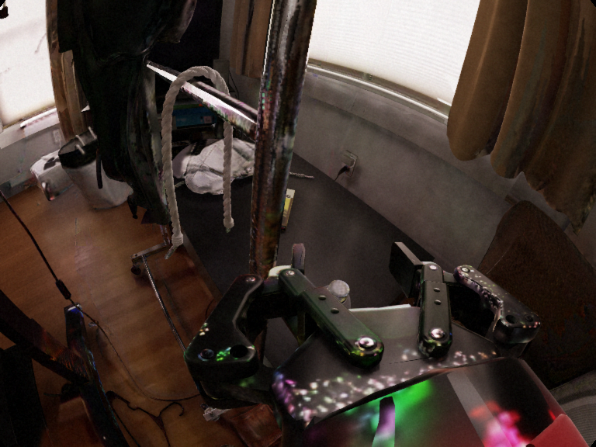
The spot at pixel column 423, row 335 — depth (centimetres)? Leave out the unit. 7.0
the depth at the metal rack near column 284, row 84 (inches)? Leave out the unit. 4.8
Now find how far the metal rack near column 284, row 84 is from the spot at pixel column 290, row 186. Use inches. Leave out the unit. 28.9
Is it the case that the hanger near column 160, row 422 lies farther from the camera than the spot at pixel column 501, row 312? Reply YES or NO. YES
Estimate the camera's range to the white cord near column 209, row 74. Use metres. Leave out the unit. 0.234
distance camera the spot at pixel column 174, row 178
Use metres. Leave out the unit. 0.801
